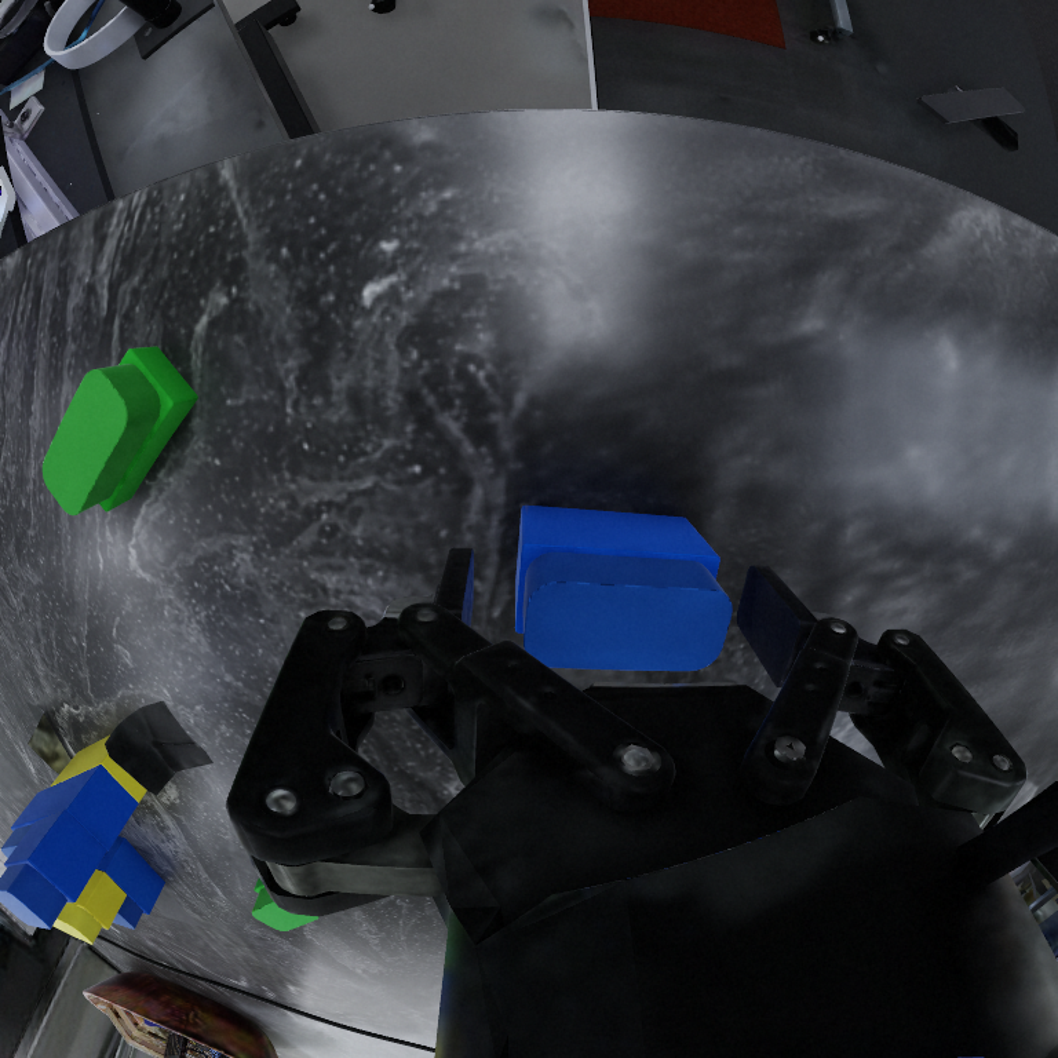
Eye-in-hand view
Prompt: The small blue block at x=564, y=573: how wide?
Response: 6.4cm

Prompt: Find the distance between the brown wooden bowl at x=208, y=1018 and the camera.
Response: 39.5cm

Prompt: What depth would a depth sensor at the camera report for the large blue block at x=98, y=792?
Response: 18.6cm

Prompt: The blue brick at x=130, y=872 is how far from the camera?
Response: 27.0cm

